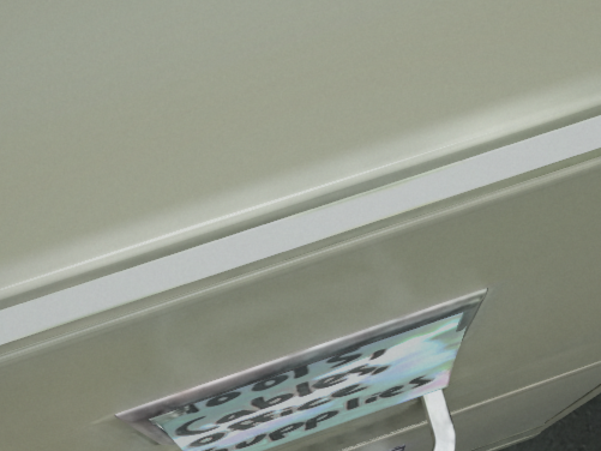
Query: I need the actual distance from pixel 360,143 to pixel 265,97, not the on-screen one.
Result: 1.4 cm
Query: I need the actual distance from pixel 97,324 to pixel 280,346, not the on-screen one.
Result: 5.9 cm
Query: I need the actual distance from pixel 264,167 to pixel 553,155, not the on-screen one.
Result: 4.5 cm
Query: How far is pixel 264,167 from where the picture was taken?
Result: 13.0 cm
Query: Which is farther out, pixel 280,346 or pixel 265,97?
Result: Pixel 280,346
